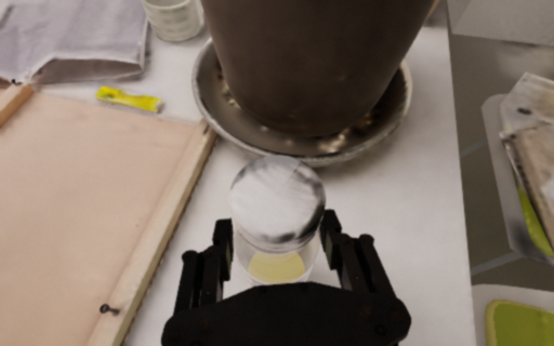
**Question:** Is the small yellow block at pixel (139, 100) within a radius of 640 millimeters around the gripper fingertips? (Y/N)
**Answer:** Y

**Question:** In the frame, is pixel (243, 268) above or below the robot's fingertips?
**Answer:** below

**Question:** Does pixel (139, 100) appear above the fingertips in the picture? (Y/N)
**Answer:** Y

